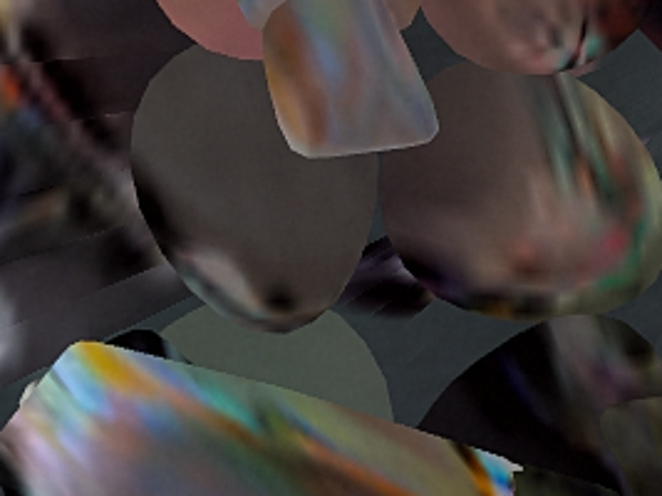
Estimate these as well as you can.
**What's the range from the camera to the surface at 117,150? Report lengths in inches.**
4.8 inches

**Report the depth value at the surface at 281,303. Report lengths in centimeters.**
11.7 centimeters

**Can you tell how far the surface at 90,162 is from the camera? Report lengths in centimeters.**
12.2 centimeters

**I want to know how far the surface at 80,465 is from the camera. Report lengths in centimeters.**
10.8 centimeters

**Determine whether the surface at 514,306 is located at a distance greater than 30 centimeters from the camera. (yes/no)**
No

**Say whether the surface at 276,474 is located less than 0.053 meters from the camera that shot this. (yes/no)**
No

